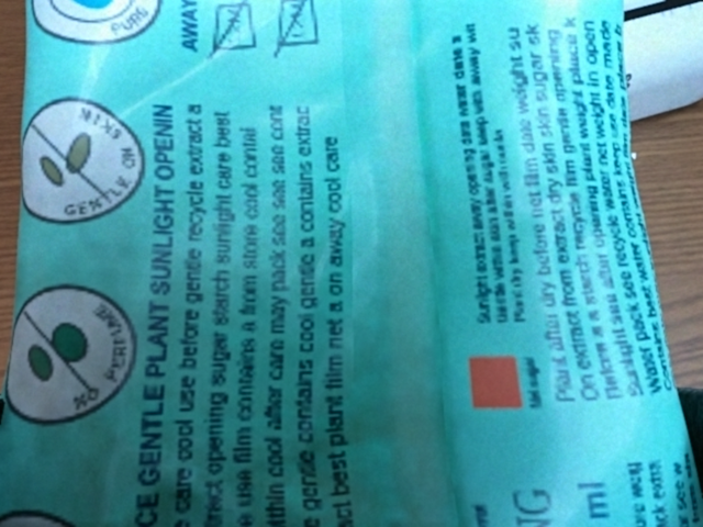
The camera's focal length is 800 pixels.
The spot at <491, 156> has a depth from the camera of 0.082 metres.
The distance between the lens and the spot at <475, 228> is 0.081 metres.
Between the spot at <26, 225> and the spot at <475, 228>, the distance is 0.043 metres.
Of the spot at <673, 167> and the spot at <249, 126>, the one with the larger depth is the spot at <673, 167>.
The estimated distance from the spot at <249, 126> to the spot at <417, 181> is 0.018 metres.
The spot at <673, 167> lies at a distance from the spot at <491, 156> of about 0.391 metres.
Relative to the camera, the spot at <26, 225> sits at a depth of 0.076 metres.
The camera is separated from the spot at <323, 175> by 0.082 metres.
